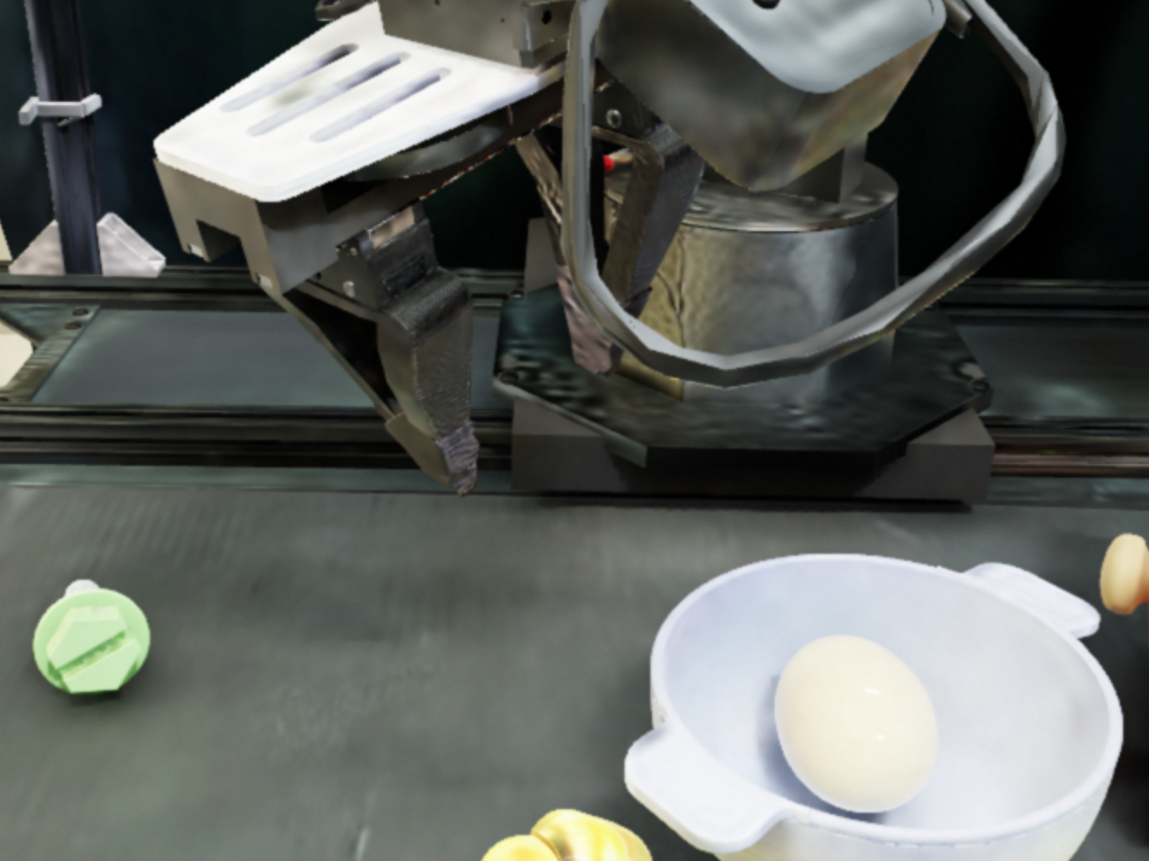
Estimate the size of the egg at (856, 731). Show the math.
True size ~ 4.8 cm
Edge pixels: (856, 637), (856, 812)
Size in the image = 812 - 637 = 175 px
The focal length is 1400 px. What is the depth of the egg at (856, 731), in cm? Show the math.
Distance from the camera = focal length * true size / size in the image = 1400 * 4.8 / 175 = 38.4 cm
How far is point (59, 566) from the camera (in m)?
0.51
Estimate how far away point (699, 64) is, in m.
0.24
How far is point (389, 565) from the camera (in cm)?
51.3
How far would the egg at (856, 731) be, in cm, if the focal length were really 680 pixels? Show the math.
Distance from the camera = focal length * true size / size in the image = 680 * 4.8 / 175 = 18.7 cm
